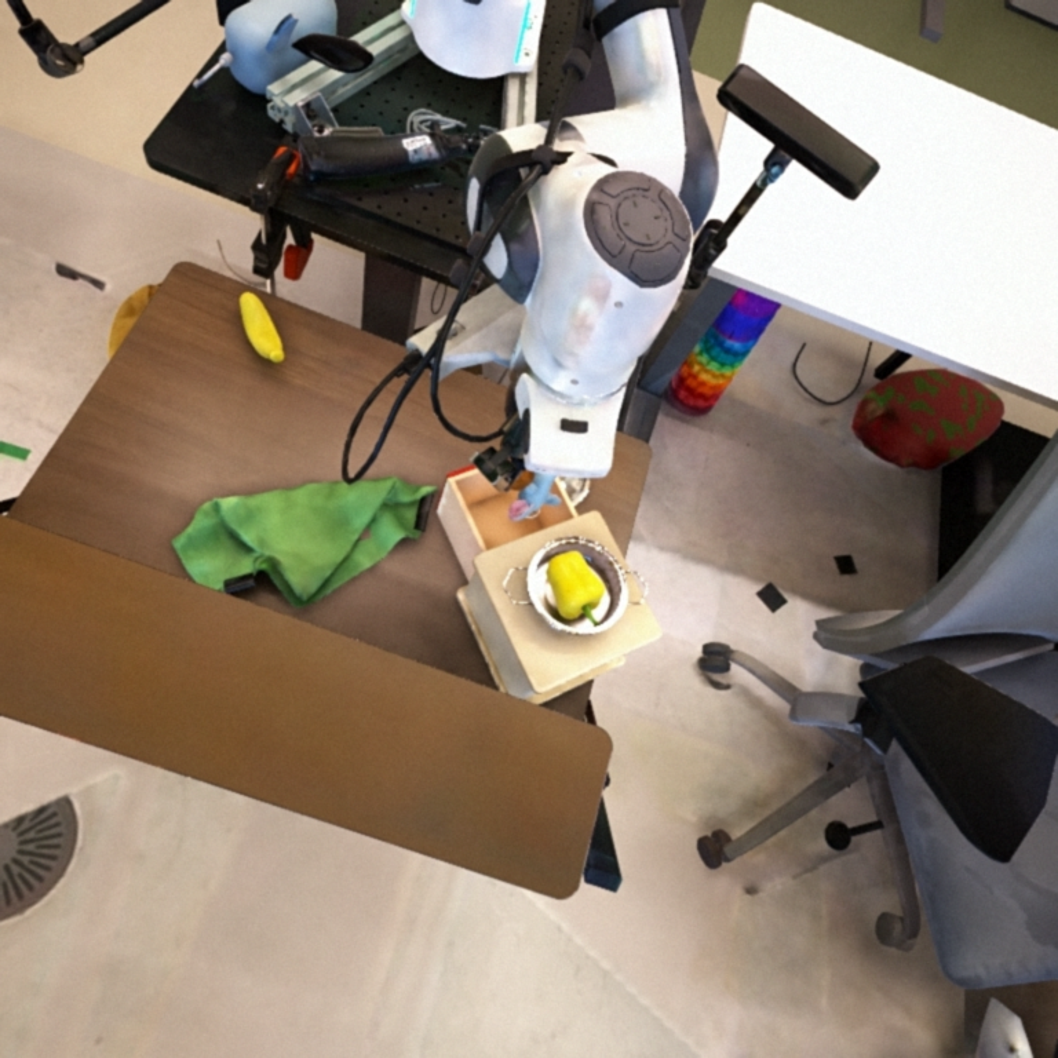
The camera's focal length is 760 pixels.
Prompt: I'm curious how wide the green cloth at column 324, row 551 is.
A: 128 millimetres
B: 468 millimetres
C: 245 millimetres
Response: A: 128 millimetres

Prompt: Please compute the straight-line distance between the black cylinder at column 353, row 152 and the green cloth at column 324, row 551.
A: 293 millimetres
B: 477 millimetres
Response: B: 477 millimetres

Prompt: please estimate depth for the yellow pepper at column 569, row 588
A: 432 millimetres
B: 714 millimetres
C: 1182 millimetres
D: 261 millimetres
Response: B: 714 millimetres

Prompt: How far into the scene is the green cloth at column 324, row 551, counting from the camera?
A: 816 millimetres
B: 1458 millimetres
Response: A: 816 millimetres

Prompt: Report the depth value at the yellow banana at column 261, row 342.
A: 877 millimetres
B: 1523 millimetres
Response: A: 877 millimetres

